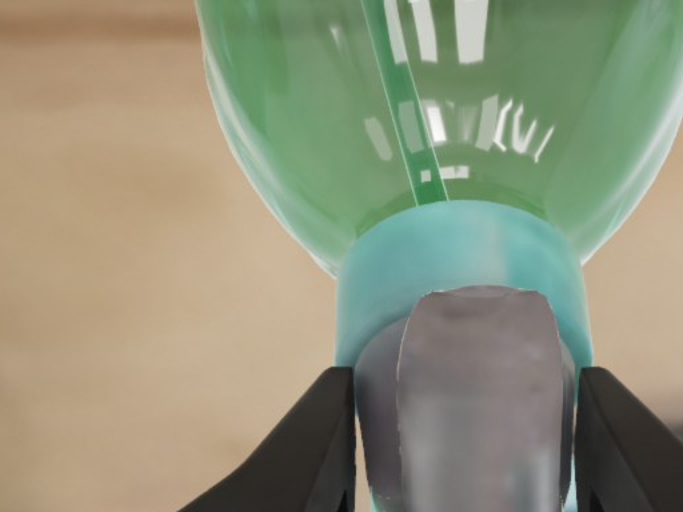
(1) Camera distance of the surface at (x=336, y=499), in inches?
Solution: 5.2 inches
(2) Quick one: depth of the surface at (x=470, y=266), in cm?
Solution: 14.4 centimeters
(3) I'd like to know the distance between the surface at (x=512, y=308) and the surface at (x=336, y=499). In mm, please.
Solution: 31 millimeters
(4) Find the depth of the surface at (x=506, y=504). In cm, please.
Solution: 11.8 centimeters
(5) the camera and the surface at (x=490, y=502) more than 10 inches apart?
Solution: no
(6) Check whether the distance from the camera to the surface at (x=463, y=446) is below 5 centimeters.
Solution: no
